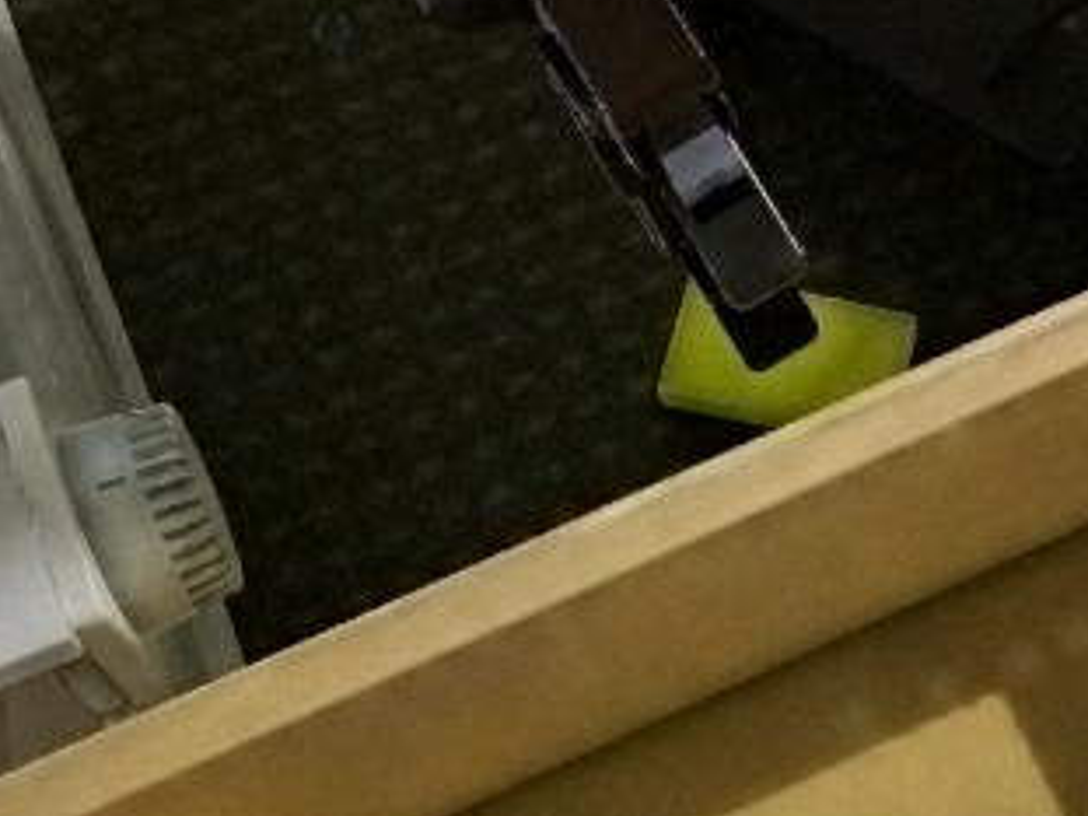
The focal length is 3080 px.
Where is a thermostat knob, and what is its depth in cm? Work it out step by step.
Location: (134, 457)
Edge pixels: (111, 417), (190, 615)
Size in the image = sqrt((190 - 111)^2 + (615 - 417)^2) = 213 px
Real size: about 6.1 cm
Depth = focal length * real size / size in the image = 3080 * 6.1 / 213 = 88.2 cm
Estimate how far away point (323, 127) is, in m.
1.58
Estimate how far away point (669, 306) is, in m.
1.53
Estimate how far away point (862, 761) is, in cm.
86.3
